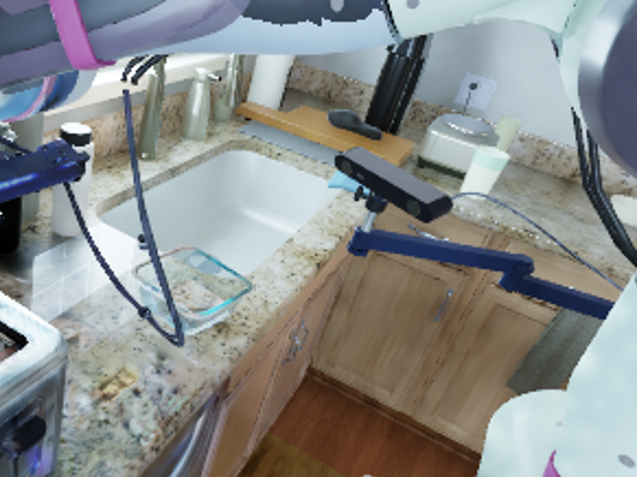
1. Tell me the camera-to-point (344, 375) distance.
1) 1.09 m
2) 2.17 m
2)
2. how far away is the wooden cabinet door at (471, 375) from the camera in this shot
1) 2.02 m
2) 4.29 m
1)
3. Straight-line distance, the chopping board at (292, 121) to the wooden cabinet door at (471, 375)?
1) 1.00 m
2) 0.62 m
1)
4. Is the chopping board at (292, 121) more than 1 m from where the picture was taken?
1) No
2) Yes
2)
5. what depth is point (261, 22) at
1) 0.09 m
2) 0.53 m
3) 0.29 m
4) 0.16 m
3)
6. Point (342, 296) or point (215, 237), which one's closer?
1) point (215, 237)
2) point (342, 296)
1)
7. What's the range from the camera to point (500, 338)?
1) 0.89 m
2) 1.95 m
2)
